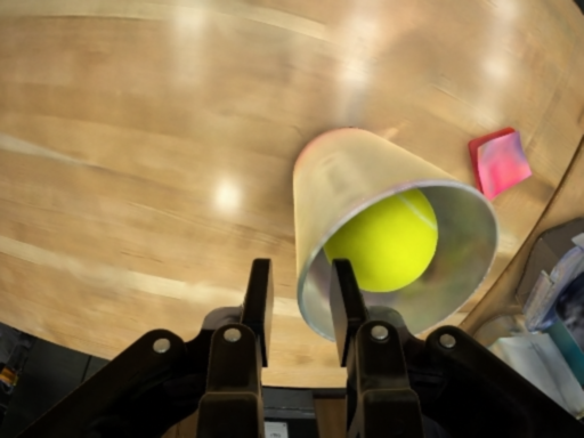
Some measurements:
**Does the pink sticky notes seen at (501, 171) appear on the right-hand side relative to the gripper? Answer yes or no.**
yes

**How far ahead along the tool axis is the pink sticky notes seen at (501, 171) from the TCP, in millimeters?**
131 mm

**For the fingers to point straight at the surface at (427, 108), how much horizontal and vertical travel is needed, in millimeters?**
99 mm to the right and 63 mm up

**I'd like the distance from the camera to the surface at (35, 189). Report lengths in millimeters.**
202 mm

**Operator question: how far should I jog the arm left/right and up/down to center on the surface at (35, 189), in millimeters?**
234 mm to the left and 11 mm up

**Work out where to send the fingers, relative to themselves, to reach the surface at (430, 155). Report lengths in millimeters.**
110 mm to the right, 25 mm up and 128 mm forward

**I need the approach-axis distance from the fingertips to the surface at (427, 108). Report lengths in millimeters.**
121 mm

